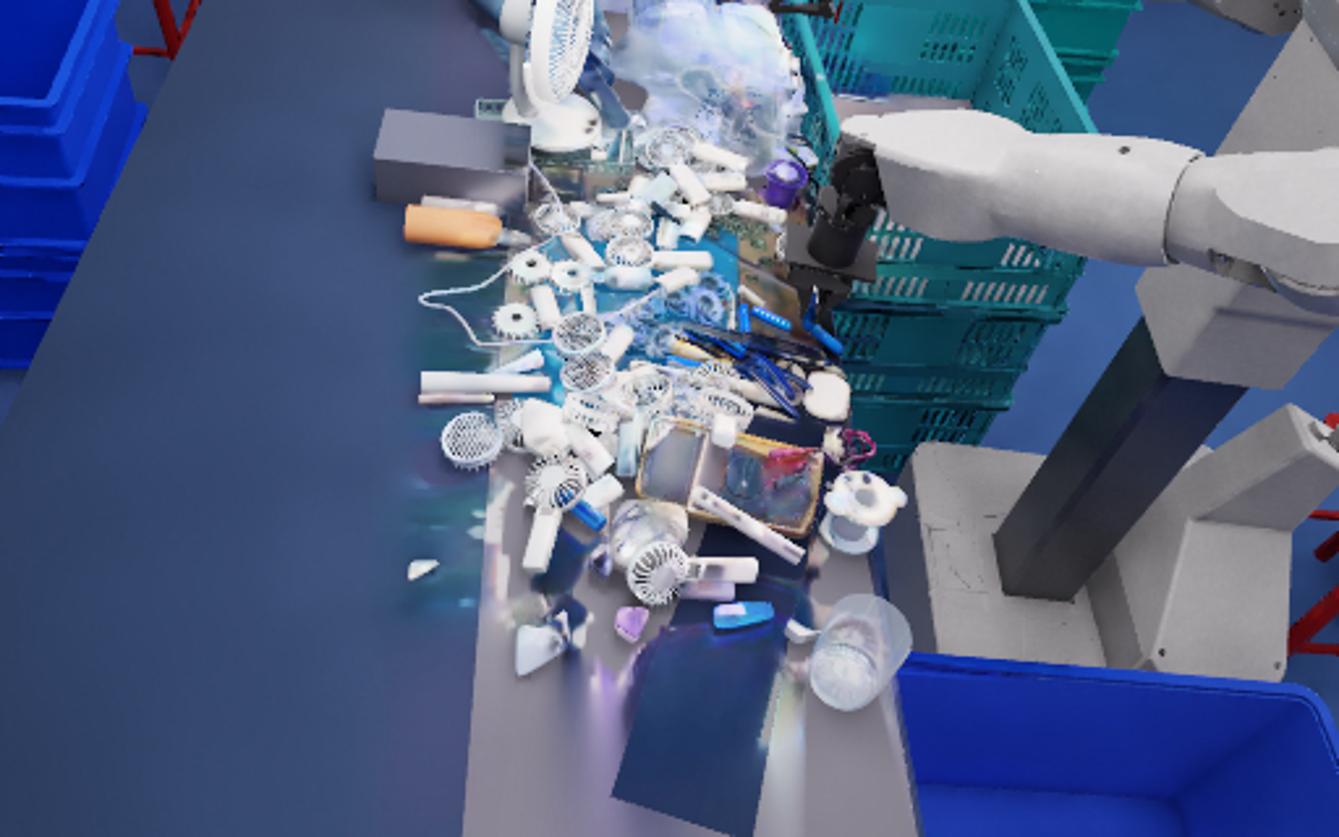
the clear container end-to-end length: 11 centimeters.
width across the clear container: 7 centimeters.
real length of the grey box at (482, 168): 19 centimeters.
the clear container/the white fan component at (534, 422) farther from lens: The white fan component.
